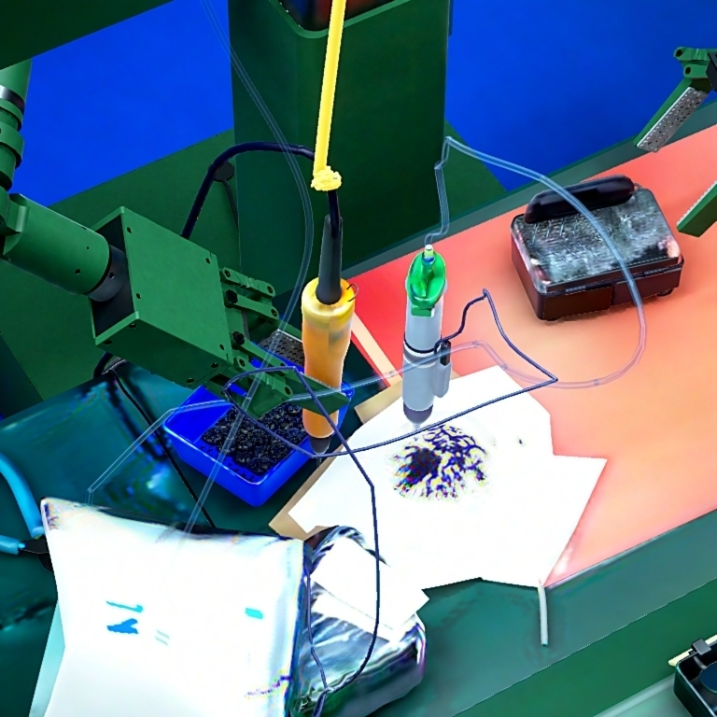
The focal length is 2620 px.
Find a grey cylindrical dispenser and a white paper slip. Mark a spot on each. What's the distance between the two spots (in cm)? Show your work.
Grey cylindrical dispenser: pixel (423, 274), depth ~ 177.6 cm
White paper slip: pixel (336, 576), depth ~ 186.2 cm
Difference in the image plane ~ 22.1 cm
Depth difference = 186.2 - 177.6 = 8.6 cm
Total distance = sqrt(difference in the image plane**2 + depth difference**2) = sqrt(22.1**2 + 8.6**2) = 23.7 cm
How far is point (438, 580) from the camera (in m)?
1.909
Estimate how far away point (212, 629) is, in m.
1.799
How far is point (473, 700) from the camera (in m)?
1.863
